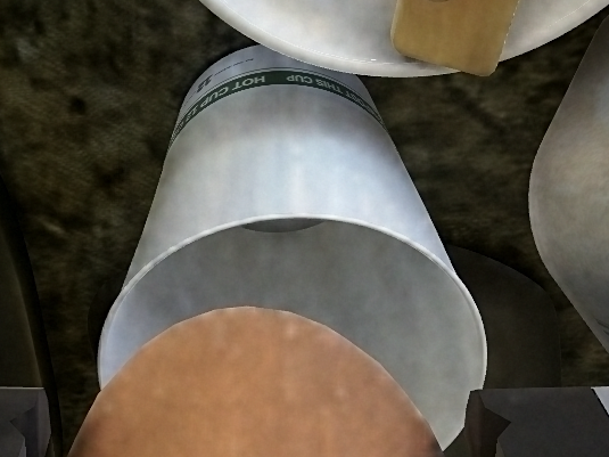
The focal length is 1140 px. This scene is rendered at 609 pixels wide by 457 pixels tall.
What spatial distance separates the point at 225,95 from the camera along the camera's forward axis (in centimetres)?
30.2

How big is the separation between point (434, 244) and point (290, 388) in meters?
0.164

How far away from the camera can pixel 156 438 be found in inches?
3.47

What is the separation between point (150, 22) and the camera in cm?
32.3

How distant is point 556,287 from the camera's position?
1.259ft

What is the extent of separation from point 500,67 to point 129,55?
0.108 m

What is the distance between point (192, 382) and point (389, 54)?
0.594 feet

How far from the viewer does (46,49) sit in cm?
32.5

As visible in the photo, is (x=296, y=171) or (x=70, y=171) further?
(x=70, y=171)

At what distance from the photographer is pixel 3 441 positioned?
8.5cm

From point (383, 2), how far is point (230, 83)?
0.175 feet

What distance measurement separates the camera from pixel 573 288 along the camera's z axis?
263 mm

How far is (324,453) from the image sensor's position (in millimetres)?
87

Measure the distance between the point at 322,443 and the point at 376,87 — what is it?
0.848ft

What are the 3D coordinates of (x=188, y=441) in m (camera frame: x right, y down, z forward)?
(-0.009, 0.016, 0.087)

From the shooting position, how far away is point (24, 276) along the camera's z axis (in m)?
0.355

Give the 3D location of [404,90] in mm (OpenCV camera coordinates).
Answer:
(29, -41, 339)

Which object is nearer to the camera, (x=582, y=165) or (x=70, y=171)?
(x=582, y=165)

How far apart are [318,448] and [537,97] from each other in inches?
10.66

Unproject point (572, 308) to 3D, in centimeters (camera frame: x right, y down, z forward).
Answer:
(9.0, 2.7, 38.9)
